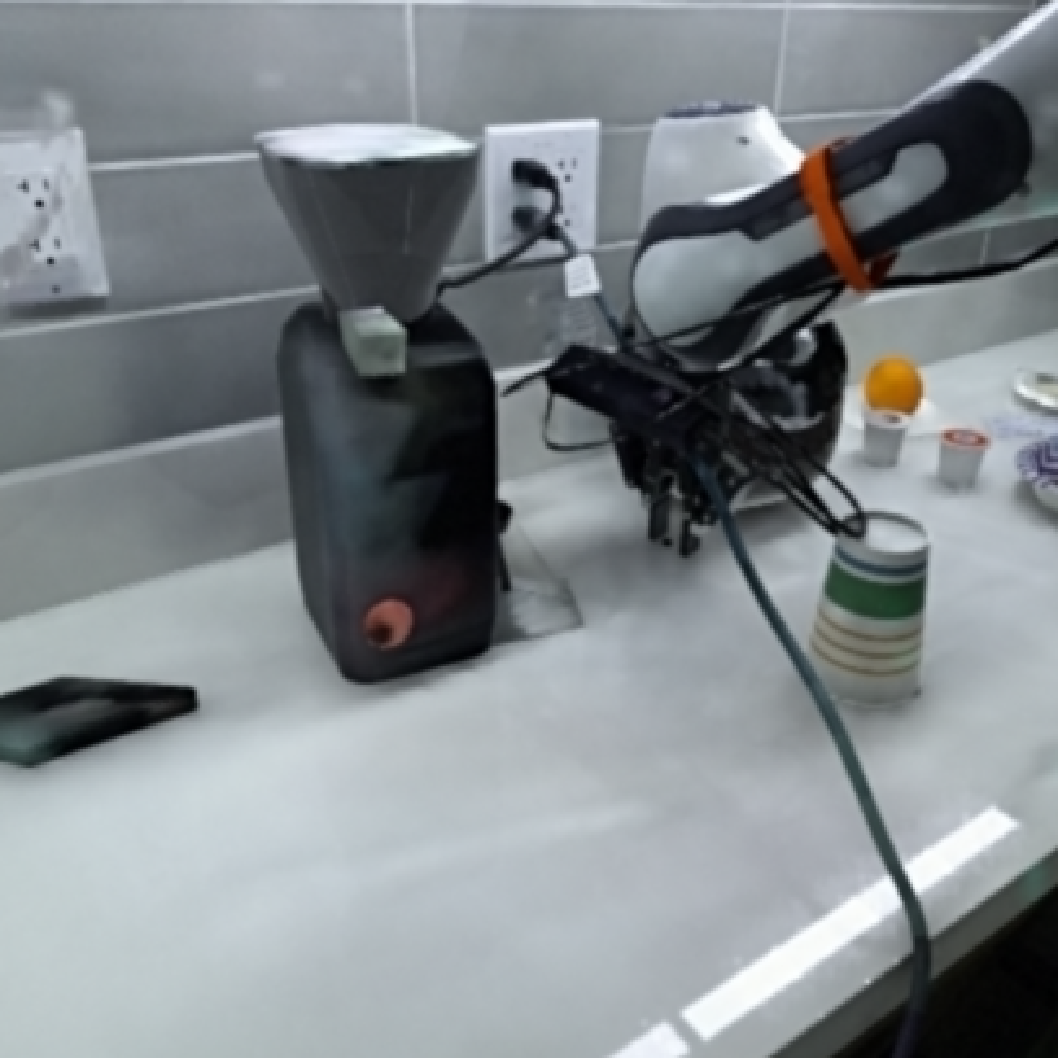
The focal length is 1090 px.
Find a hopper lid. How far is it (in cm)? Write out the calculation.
Pixel: (340, 143)
Edges: (256, 146), (482, 146)
Span in the image = 482 - 256 = 226 px
True span ≈ 13.3 cm
Distance from the camera = focal length × true span / span in the image = 1090 × 13.3 / 226 = 64.1 cm
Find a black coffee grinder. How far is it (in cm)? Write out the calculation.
Pixel: (385, 613)
Edges: (371, 166), (408, 676)
Span in the image = √((408 - 371)² + (676 - 166)²) = 511 px
True span ≈ 33.0 cm
Distance from the camera = focal length × true span / span in the image = 1090 × 33.0 / 511 = 70.4 cm
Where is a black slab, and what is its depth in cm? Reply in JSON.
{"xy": [9, 729], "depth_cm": 66.0}
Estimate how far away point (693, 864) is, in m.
0.605
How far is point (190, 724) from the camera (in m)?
0.697
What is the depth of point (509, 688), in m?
0.744
